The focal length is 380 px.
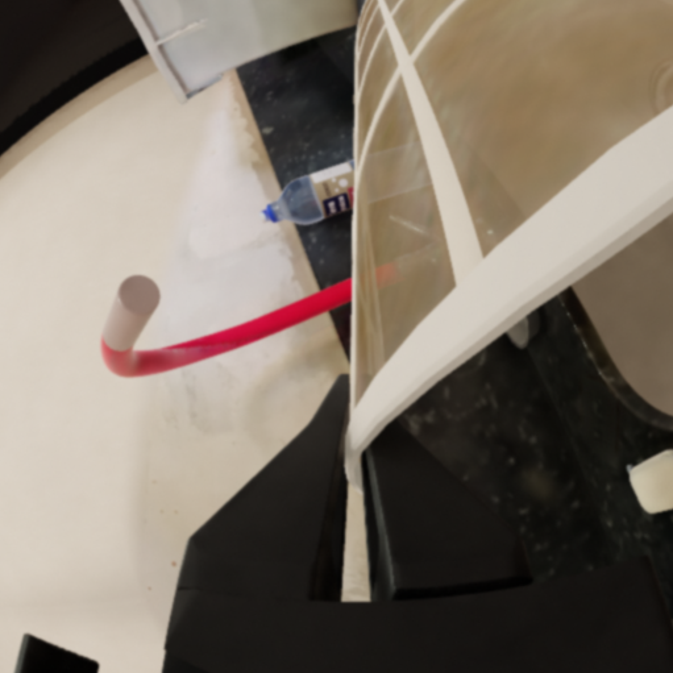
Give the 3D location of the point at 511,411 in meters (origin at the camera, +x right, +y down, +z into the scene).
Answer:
(0.186, 0.079, 0.368)

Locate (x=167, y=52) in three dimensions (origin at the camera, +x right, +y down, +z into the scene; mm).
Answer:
(-221, -367, 360)

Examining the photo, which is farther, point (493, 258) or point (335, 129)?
point (335, 129)

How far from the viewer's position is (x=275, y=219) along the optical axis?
1.433 feet

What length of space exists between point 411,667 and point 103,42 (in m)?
1.22

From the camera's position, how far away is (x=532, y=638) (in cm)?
3.2

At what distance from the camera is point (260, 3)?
1.135 feet

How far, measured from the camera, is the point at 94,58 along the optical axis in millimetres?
692

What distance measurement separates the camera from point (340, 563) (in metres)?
0.09

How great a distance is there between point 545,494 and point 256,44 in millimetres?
660

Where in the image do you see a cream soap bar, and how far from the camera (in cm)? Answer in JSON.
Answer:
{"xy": [663, 477], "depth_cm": 18.6}

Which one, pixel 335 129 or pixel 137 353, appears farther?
pixel 335 129

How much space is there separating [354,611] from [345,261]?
1.449 feet

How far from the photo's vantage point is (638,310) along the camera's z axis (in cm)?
27.2

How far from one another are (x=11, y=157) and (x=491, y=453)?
57.02 inches

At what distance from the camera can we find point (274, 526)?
49 mm

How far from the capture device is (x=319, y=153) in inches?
21.19

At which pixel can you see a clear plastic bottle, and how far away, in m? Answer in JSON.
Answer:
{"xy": [312, 200], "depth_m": 0.416}

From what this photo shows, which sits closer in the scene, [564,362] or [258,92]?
[564,362]
